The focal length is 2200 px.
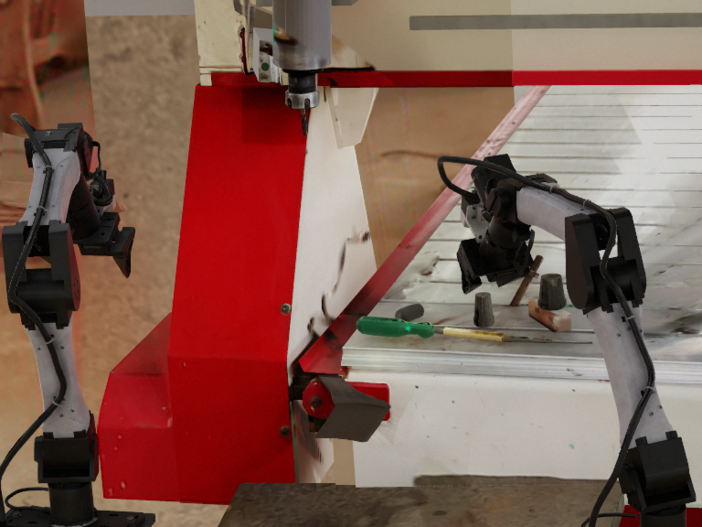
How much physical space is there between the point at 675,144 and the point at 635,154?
11.0 cm

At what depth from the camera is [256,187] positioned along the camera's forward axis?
3.518 metres

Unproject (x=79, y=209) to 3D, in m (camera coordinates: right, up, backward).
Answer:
(-0.399, 0.079, -3.228)

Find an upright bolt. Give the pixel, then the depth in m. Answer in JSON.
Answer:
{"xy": [518, 297], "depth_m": 3.542}

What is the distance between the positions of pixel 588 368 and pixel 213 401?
605 mm

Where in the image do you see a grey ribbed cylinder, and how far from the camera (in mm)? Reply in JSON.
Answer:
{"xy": [483, 319], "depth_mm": 3442}

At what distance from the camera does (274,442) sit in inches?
136.94

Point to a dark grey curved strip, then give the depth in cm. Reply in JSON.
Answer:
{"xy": [353, 422], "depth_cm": 326.9}

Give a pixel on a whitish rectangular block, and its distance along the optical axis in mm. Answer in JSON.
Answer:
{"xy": [547, 318], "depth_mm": 3411}

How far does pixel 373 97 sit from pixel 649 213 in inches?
22.16

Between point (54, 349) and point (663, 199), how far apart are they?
4.833 feet

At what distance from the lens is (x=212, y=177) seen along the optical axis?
11.619ft

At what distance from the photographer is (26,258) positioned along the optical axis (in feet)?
9.629

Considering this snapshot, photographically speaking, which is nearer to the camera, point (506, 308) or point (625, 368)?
point (625, 368)

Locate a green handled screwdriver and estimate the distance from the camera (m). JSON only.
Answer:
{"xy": [365, 328], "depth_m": 3.418}

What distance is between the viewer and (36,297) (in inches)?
117.98

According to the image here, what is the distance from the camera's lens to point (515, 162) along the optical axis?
4.425 meters

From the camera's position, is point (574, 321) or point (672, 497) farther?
point (574, 321)

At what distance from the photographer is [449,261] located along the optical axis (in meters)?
3.802

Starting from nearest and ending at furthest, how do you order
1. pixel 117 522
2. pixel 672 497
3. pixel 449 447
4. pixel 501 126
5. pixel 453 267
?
1. pixel 672 497
2. pixel 117 522
3. pixel 449 447
4. pixel 453 267
5. pixel 501 126

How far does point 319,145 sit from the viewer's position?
140.47 inches

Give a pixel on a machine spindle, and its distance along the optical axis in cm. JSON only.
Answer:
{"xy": [293, 28], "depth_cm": 324.8}

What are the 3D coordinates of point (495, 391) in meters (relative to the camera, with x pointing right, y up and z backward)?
(0.220, -0.194, -3.341)
